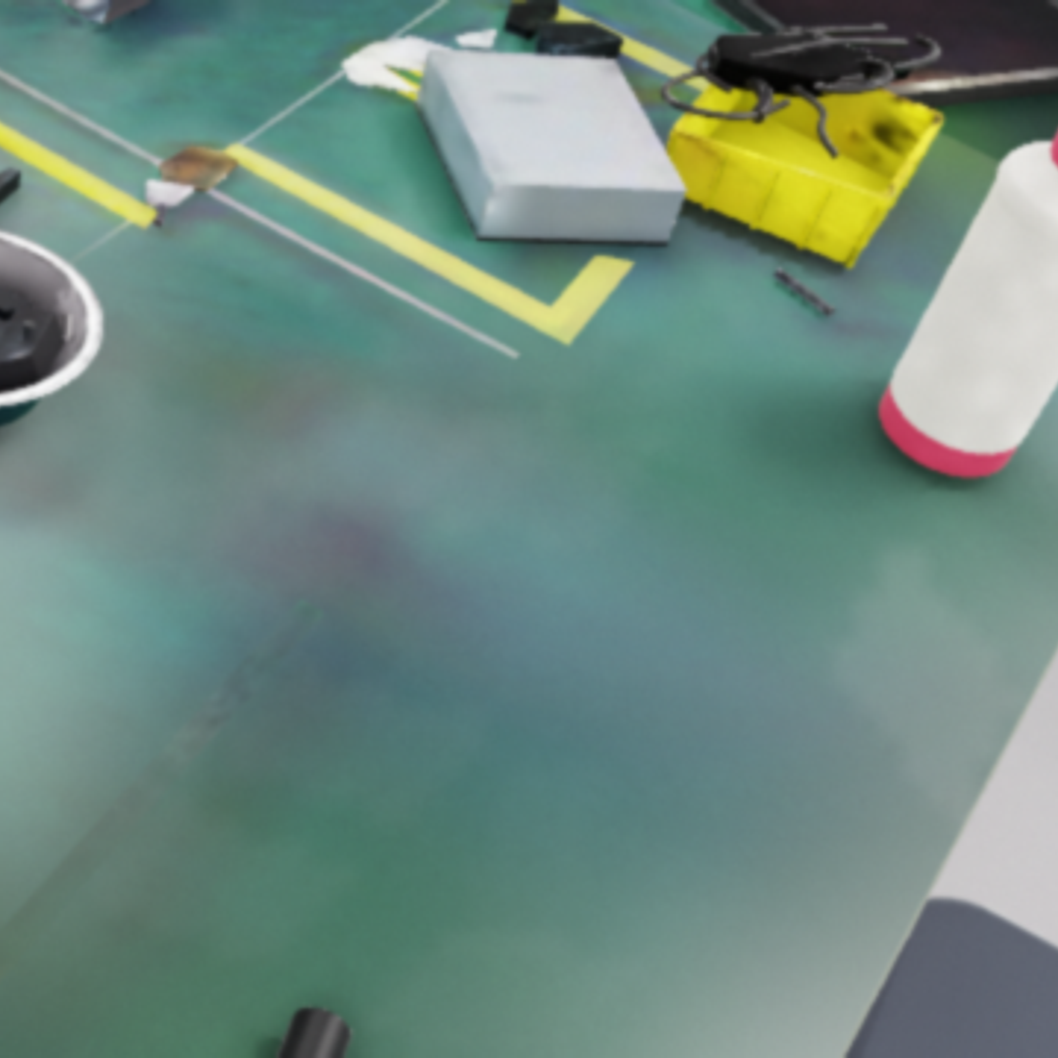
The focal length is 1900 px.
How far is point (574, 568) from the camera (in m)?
1.109
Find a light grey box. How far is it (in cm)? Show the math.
Pixel: (589, 154)
Endpoints: (432, 143), (669, 155)
Apparent span = √((669 − 432)² + (155 − 143)²) = 237 px
True span ≈ 17.0 cm
Distance from the camera = focal length × true span / apparent span = 1900 × 17.0 / 237 = 136.3 cm
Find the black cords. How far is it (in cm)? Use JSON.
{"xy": [777, 60], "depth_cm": 141.2}
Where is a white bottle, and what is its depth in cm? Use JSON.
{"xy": [983, 318], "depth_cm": 115.2}
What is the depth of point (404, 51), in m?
1.473
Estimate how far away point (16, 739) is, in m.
0.952
